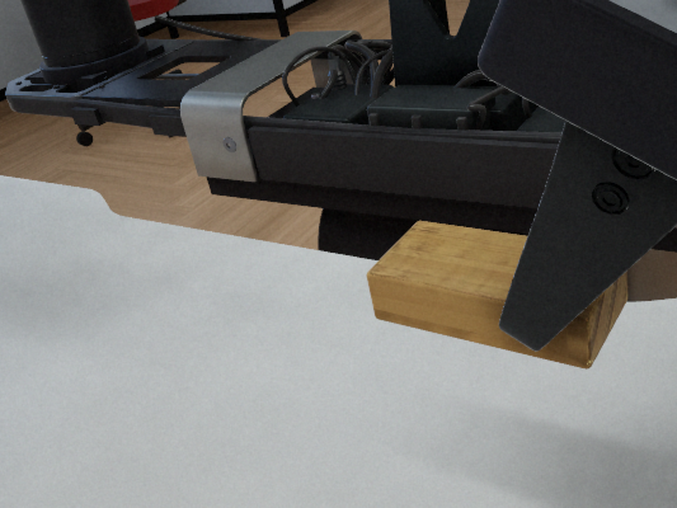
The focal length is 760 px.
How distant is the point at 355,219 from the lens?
508 mm

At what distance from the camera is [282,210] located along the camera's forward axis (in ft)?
7.10

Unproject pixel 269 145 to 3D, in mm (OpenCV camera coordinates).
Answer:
(-43, -69, 478)

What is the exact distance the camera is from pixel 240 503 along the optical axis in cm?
25.3

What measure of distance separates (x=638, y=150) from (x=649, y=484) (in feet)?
0.54

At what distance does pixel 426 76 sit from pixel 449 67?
18mm

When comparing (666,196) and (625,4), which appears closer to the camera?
(625,4)

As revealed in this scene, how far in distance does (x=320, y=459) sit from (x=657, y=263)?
0.51 metres

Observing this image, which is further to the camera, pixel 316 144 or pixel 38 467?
pixel 316 144

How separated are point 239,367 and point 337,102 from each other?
235 mm

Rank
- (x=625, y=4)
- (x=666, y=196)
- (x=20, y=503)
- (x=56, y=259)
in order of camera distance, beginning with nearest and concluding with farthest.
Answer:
(x=625, y=4), (x=666, y=196), (x=20, y=503), (x=56, y=259)

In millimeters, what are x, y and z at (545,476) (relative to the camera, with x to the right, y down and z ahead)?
(65, 70, 238)

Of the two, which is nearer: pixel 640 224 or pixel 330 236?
pixel 640 224

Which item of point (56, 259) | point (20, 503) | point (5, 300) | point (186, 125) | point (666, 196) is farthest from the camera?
point (186, 125)

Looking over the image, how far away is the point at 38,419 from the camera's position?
31.3cm

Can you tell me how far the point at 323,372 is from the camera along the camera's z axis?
30.4 cm

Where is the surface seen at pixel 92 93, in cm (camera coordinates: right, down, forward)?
(-18.8, -12.3, 58.0)

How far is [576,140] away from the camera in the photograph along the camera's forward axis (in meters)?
0.13

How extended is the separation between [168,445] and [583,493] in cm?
14.9

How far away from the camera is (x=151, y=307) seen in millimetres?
372

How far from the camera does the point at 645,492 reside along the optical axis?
0.742 feet

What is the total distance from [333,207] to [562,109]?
38.7 cm

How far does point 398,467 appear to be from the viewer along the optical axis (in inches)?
9.97
